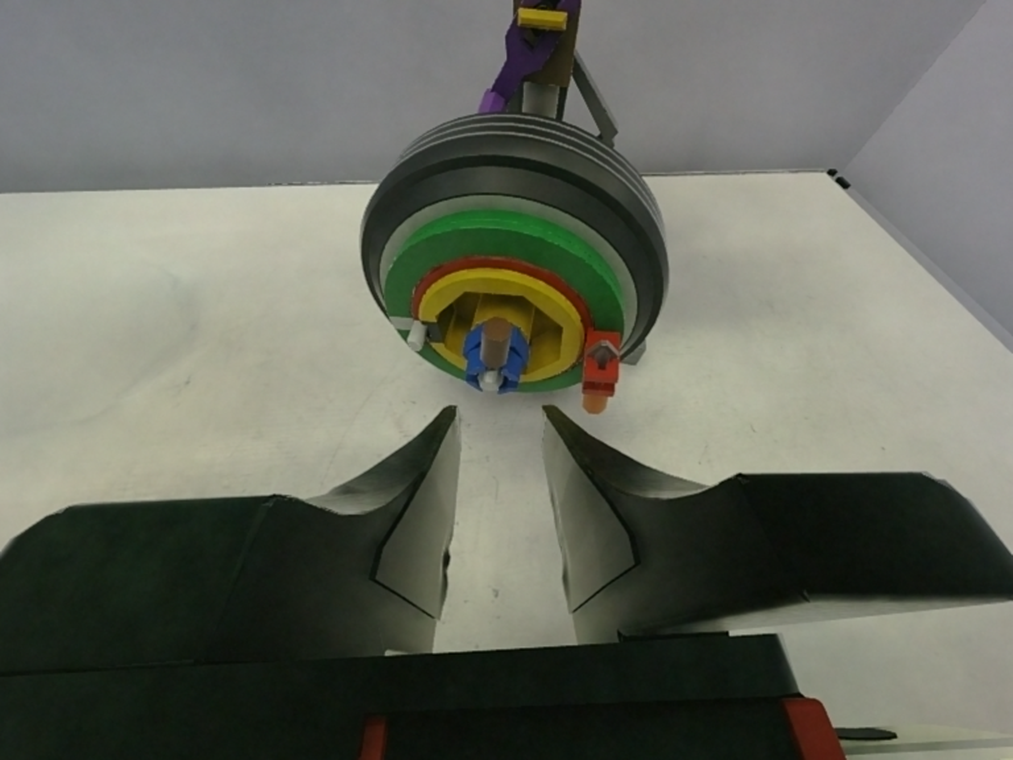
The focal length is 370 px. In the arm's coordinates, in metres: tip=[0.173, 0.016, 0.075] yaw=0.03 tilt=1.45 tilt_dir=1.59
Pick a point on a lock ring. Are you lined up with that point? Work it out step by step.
Lock ring: at (586, 317)
Spot straight below the gripper: (490, 501)
Offset right in the picture ≈ 0.042 m
Offset up in the picture ≈ 0.048 m
Picture right, in the arm's axes = (cos(yaw), sin(yaw)) = (cos(0.03), sin(0.03)) = (1.000, 0.030)
Picture up, in the arm's axes = (-sin(yaw), cos(yaw)) = (-0.030, 1.000)
Move = offset right × picture right + offset up × picture up = 0.042 × (1.000, 0.030) + 0.048 × (-0.030, 1.000) = (0.041, 0.049) m
Target = tip + move = (0.173, 0.016) + (0.041, 0.049) = (0.214, 0.065) m
Length of the move = √(0.041² + 0.049²) = 0.064 m
Lined up (within 0.02 m)? 0.064 ≥ 0.02, so no
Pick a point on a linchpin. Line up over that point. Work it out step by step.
Linchpin: at (493, 359)
Spot straight below the gripper: (490, 501)
Offset right in the picture ≈ -0.001 m
Offset up in the picture ≈ 0.025 m
Picture right, in the arm's axes = (cos(yaw), sin(yaw)) = (cos(0.03), sin(0.03)) = (1.000, 0.030)
Picture up, in the arm's axes = (-sin(yaw), cos(yaw)) = (-0.030, 1.000)
Move = offset right × picture right + offset up × picture up = -0.001 × (1.000, 0.030) + 0.025 × (-0.030, 1.000) = (-0.002, 0.025) m
Target = tip + move = (0.173, 0.016) + (-0.002, 0.025) = (0.171, 0.041) m
Length of the move = √((-0.002)² + 0.025²) = 0.025 m
Lined up to begin with (within 0.02 m)? 0.025 ≥ 0.02, so no
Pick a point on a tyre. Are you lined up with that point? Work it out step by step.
Tyre: at (453, 161)
Spot straight below the gripper: (490, 501)
Offset right in the picture ≈ -0.018 m
Offset up in the picture ≈ 0.080 m
Picture right, in the arm's axes = (cos(yaw), sin(yaw)) = (cos(0.03), sin(0.03)) = (1.000, 0.030)
Picture up, in the arm's axes = (-sin(yaw), cos(yaw)) = (-0.030, 1.000)
Move = offset right × picture right + offset up × picture up = -0.018 × (1.000, 0.030) + 0.080 × (-0.030, 1.000) = (-0.020, 0.079) m
Target = tip + move = (0.173, 0.016) + (-0.020, 0.079) = (0.153, 0.095) m
Length of the move = √((-0.020)² + 0.079²) = 0.081 m
Lined up (within 0.02 m)? 0.081 ≥ 0.02, so no
